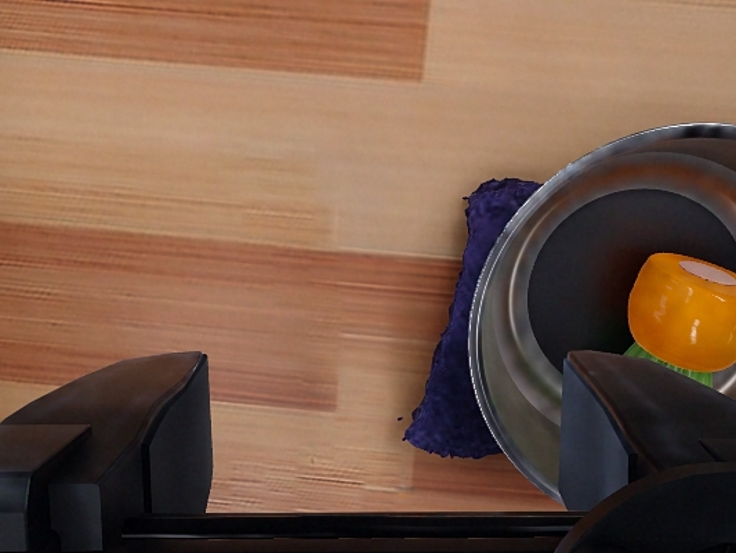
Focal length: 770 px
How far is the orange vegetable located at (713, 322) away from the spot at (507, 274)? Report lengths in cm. 6.5 cm
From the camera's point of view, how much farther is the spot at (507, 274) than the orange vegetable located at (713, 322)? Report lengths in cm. 3.8 cm
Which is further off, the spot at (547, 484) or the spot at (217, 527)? the spot at (547, 484)
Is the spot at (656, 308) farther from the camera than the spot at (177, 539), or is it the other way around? the spot at (656, 308)
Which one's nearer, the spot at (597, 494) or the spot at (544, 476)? the spot at (597, 494)
